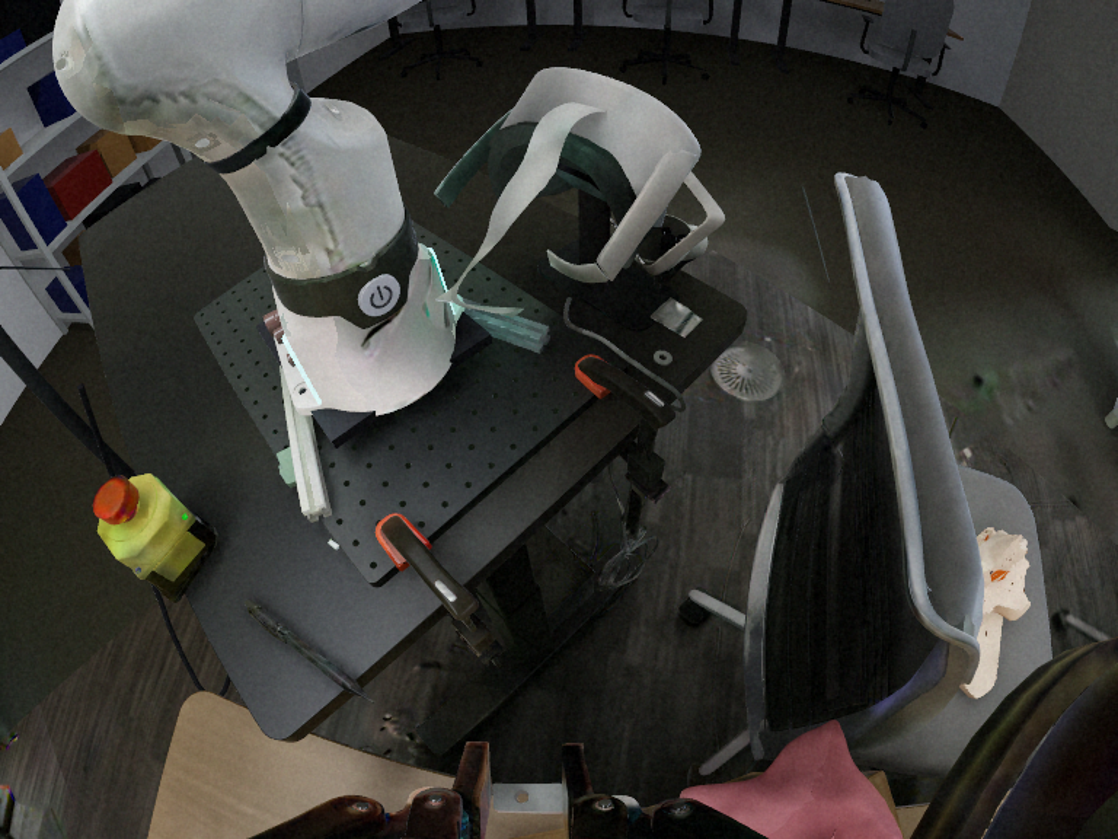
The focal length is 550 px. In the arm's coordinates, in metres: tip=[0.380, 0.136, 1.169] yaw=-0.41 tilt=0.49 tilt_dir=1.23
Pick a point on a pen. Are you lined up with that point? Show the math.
Pen: at (283, 635)
Going straight down, the gripper lands at: (573, 768)
Error right in the picture ~ -0.211 m
Error up in the picture ~ 0.083 m
Picture right, in the arm's axes = (cos(yaw), sin(yaw)) = (cos(-0.41), sin(-0.41)) = (0.917, -0.399)
Picture up, in the arm's axes = (-sin(yaw), cos(yaw)) = (0.399, 0.917)
Move = error right * picture right + error up * picture up = -0.211 * (0.917, -0.399) + 0.083 * (0.399, 0.917) = (-0.160, 0.160) m
Target = tip + move = (0.380, 0.136) + (-0.160, 0.160) = (0.220, 0.296) m
Distance to move = sqrt((-0.160)**2 + 0.160**2) = 0.226 m
Lined up (within 0.02 m)? 0.226 >= 0.02, so no
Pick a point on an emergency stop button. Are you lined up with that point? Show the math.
Emergency stop button: at (124, 509)
Going straight down, the gripper lands at: (573, 768)
Error right in the picture ~ -0.340 m
Error up in the picture ~ 0.145 m
Picture right, in the arm's axes = (cos(yaw), sin(yaw)) = (cos(-0.41), sin(-0.41)) = (0.917, -0.399)
Picture up, in the arm's axes = (-sin(yaw), cos(yaw)) = (0.399, 0.917)
Move = error right * picture right + error up * picture up = -0.340 * (0.917, -0.399) + 0.145 * (0.399, 0.917) = (-0.254, 0.269) m
Target = tip + move = (0.380, 0.136) + (-0.254, 0.269) = (0.126, 0.405) m
Distance to move = sqrt((-0.254)**2 + 0.269**2) = 0.370 m
Lined up (within 0.02 m)? 0.370 >= 0.02, so no
